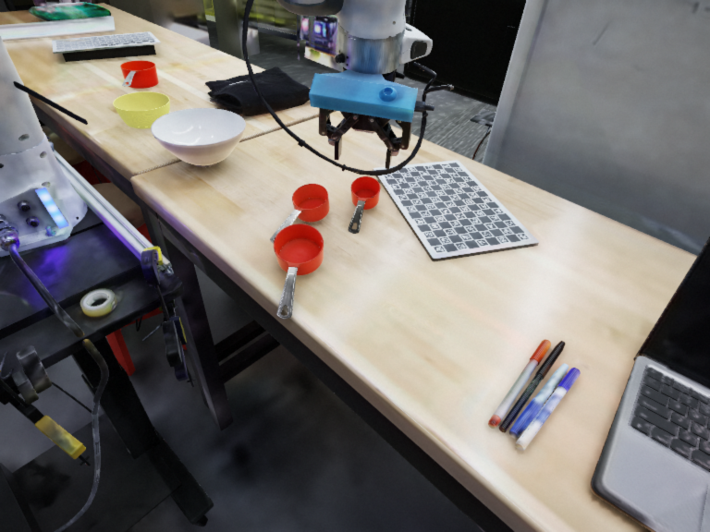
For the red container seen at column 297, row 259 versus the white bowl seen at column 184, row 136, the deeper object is the white bowl.
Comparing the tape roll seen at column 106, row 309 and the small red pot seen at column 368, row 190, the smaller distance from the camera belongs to the tape roll.
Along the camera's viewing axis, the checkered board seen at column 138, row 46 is 133.5 cm out.
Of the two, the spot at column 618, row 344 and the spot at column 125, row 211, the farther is the spot at column 125, row 211.
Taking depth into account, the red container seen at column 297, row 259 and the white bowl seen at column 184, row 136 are 43.5 cm apart.
